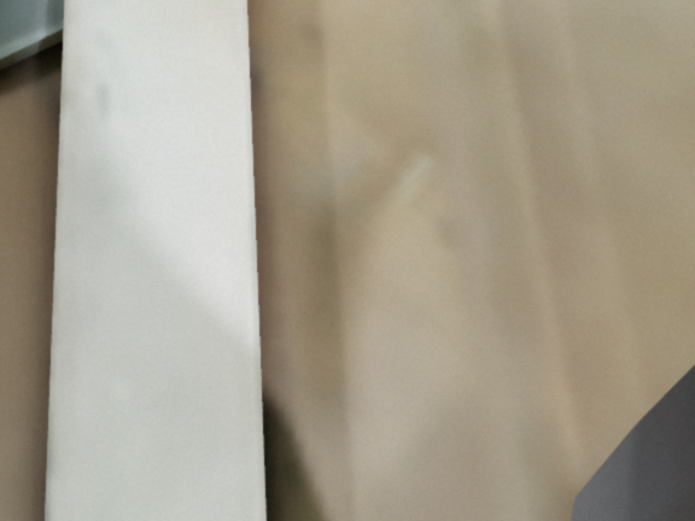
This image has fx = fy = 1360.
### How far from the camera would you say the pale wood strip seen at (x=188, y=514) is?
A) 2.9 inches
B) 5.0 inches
B

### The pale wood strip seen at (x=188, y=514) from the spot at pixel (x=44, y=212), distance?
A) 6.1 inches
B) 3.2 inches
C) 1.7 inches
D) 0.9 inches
C

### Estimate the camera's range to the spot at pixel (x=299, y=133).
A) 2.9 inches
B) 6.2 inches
B

